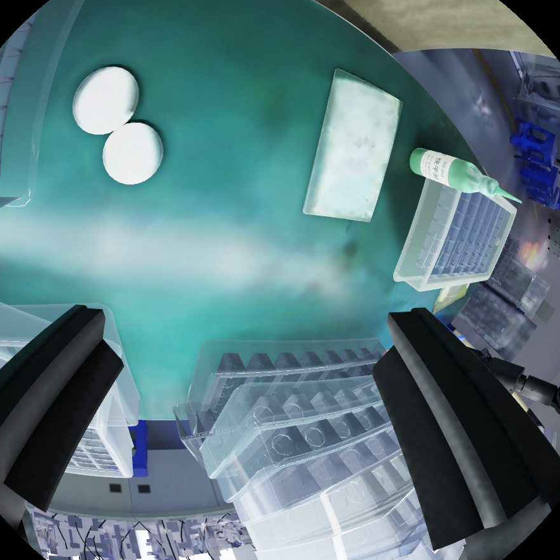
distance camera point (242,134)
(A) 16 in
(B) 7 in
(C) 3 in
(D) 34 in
B
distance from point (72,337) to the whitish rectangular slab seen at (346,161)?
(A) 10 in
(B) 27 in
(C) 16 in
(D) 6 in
A
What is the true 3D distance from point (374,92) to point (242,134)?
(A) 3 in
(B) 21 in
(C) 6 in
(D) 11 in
C
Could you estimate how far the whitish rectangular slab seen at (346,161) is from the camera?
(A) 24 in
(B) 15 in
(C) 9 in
C
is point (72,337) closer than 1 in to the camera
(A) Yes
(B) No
B
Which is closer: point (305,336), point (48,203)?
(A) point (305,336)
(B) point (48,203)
B
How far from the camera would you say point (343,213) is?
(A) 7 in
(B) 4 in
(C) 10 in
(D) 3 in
C
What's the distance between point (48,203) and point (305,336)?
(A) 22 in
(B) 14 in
B
